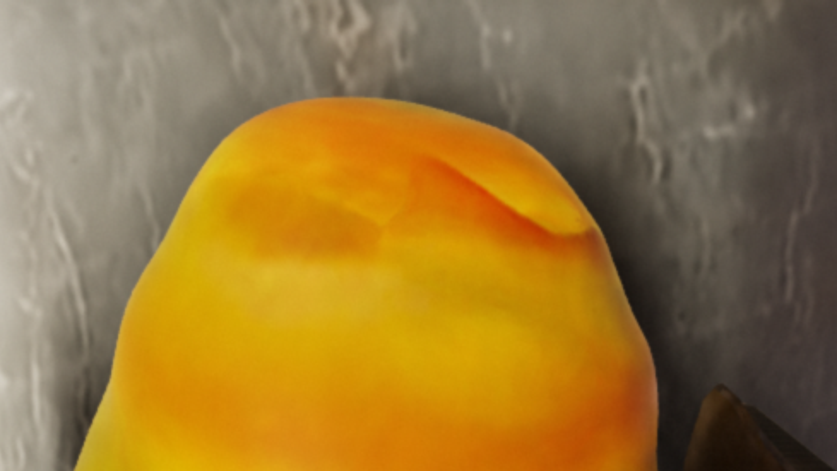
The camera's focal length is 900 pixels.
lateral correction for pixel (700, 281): Right 5.4 cm
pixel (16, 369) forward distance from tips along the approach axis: 2.5 cm
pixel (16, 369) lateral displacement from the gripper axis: Left 4.1 cm
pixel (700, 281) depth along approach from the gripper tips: 2.8 cm
